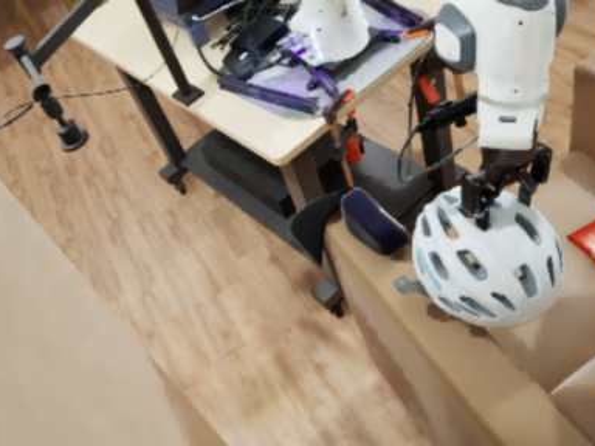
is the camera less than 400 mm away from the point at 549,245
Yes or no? No.
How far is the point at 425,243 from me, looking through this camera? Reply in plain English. It's 997 mm away.
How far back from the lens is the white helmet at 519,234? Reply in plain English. That's 930 mm.
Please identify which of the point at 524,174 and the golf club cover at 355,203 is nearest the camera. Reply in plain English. It's the point at 524,174.
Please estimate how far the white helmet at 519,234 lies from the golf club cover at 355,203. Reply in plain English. About 332 mm, straight-line.
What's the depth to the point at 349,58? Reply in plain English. It's 1493 mm away.
